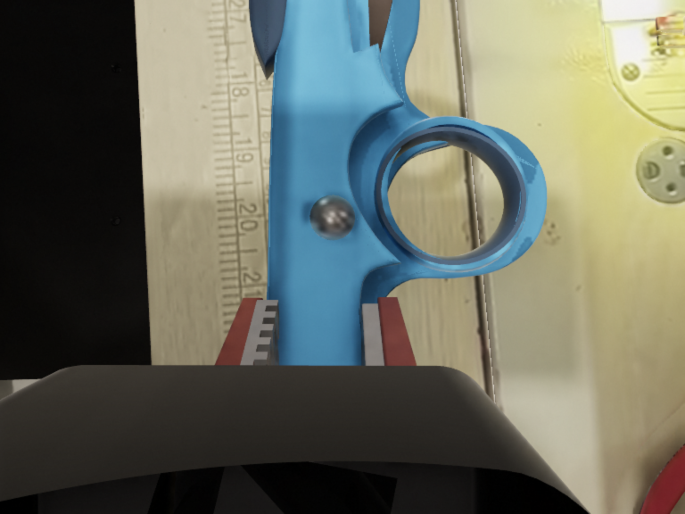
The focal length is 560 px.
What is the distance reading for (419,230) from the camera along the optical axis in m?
0.20

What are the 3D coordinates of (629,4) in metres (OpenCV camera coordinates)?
(0.108, -0.095, 0.212)

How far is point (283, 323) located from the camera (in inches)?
4.20

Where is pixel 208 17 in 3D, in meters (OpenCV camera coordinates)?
(-0.050, -0.090, 0.210)

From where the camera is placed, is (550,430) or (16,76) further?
(16,76)

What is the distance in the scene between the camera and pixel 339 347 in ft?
0.35

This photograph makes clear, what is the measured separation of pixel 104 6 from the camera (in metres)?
0.69

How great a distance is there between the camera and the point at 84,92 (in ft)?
2.23

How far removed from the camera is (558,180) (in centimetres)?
20.6

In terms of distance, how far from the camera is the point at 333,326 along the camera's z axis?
0.353 feet

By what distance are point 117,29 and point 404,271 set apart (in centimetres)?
69.8

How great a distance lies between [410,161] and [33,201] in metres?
0.61

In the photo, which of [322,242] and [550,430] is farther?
[550,430]

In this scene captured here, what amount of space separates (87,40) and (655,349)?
0.71m

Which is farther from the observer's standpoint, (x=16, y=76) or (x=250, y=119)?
(x=16, y=76)

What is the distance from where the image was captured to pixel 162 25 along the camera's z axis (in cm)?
21.0

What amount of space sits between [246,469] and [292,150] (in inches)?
3.34
